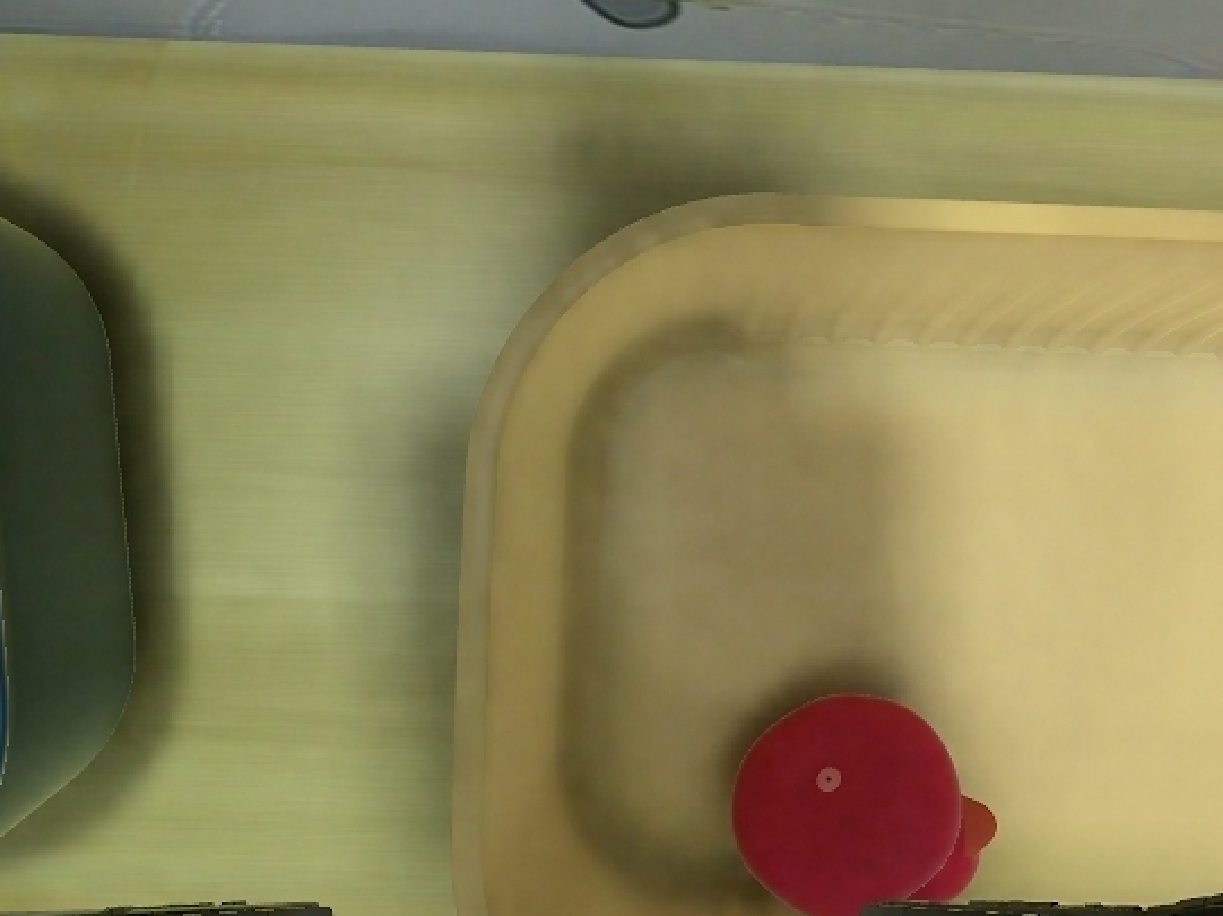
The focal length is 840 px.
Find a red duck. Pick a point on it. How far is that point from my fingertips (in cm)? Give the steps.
Where the fingertips would meet: at (593, 888), depth ~ 9.9 cm
Red duck: at (808, 785), depth ~ 17.4 cm
Forward = object depth - fingertip depth = 17.4 - 9.9 = 7.5 cm
Right of the fingertips ~ 3.9 cm
Down from the fingertips ~ 1.8 cm
Total distance = sqrt(forward**2 + right**2 + down**2) = sqrt(7.5**2 + 3.9**2 + 1.8**2) = 8.6 cm
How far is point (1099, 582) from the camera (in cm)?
20.1
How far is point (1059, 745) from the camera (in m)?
0.20
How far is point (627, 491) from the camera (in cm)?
19.9
